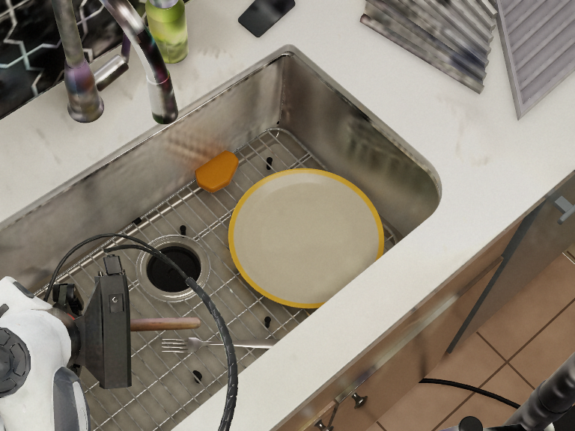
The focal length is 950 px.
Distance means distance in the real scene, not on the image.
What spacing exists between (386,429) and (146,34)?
1.36 m

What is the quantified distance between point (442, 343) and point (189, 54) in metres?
0.85

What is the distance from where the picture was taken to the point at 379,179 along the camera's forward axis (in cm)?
166.8

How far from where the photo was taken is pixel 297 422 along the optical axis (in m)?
1.50

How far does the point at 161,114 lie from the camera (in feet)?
4.14

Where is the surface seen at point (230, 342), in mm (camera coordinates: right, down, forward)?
(-64, 142, 1066)

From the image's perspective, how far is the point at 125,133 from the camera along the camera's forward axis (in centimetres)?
151.3

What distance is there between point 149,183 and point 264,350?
1.140 feet

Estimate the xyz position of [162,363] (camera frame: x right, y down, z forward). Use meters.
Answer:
(-0.209, 0.248, 1.599)

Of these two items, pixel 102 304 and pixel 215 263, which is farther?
pixel 215 263

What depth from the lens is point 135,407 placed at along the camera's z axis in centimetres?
156.1

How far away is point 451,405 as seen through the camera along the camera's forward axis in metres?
2.29

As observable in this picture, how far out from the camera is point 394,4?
1.67 metres

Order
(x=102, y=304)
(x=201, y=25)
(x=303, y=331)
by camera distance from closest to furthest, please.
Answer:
(x=102, y=304)
(x=303, y=331)
(x=201, y=25)

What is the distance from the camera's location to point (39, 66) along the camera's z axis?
148.6 centimetres

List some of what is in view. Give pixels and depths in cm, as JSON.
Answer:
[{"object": "sink rack", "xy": [134, 224], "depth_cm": 167.9}, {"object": "orange block", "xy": [207, 177], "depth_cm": 171.1}, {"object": "brown wooden cooking spoon", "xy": [191, 325], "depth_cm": 130.5}, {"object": "yellow-rimmed plate", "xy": [281, 231], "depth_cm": 168.4}, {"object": "fork", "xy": [195, 342], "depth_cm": 157.6}]

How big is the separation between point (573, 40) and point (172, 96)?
0.77m

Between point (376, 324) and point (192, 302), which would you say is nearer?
point (376, 324)
